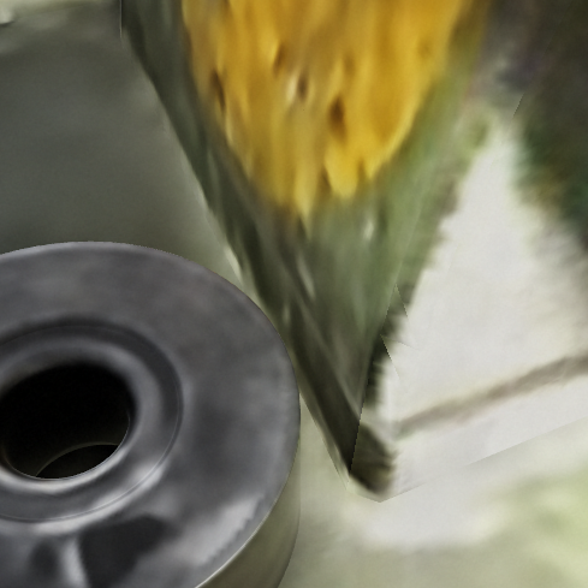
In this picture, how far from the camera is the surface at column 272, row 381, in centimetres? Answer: About 19.2 centimetres.
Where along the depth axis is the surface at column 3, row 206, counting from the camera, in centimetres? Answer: About 28.8 centimetres.
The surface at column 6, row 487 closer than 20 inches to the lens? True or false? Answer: True.
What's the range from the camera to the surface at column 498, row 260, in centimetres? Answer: About 16.3 centimetres.
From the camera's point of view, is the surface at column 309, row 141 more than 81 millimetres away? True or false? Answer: True.
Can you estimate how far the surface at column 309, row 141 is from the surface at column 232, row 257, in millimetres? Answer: About 73 millimetres.
